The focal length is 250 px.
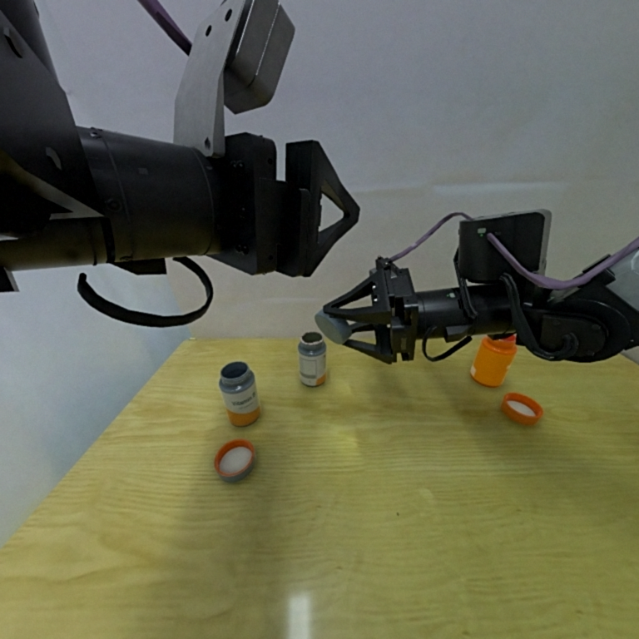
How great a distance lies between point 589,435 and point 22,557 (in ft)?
2.31

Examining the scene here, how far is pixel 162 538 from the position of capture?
264 mm

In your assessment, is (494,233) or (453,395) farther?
(453,395)

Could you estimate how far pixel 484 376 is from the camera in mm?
437

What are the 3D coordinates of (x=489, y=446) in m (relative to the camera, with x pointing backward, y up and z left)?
(-0.349, -0.178, -0.239)

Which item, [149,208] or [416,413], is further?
[416,413]

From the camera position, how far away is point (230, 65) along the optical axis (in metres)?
0.11

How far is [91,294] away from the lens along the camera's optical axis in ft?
0.35

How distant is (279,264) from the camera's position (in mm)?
150

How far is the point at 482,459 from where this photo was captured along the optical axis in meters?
0.33

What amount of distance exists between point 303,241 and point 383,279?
0.528 feet

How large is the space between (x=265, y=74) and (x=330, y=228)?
85 millimetres

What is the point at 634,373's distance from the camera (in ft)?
1.54

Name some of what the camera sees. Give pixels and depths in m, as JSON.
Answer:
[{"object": "vitamin jar lid", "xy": [240, 452], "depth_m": 0.342}, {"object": "grey jar lid", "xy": [334, 329], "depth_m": 0.295}, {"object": "orange bottle lid", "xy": [517, 405], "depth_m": 0.406}]

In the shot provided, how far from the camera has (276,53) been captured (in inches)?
4.83

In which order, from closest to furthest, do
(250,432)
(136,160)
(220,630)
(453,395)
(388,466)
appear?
(136,160)
(220,630)
(388,466)
(250,432)
(453,395)

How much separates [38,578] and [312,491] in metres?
0.27

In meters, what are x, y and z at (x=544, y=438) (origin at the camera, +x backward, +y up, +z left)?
(-0.358, -0.171, -0.325)
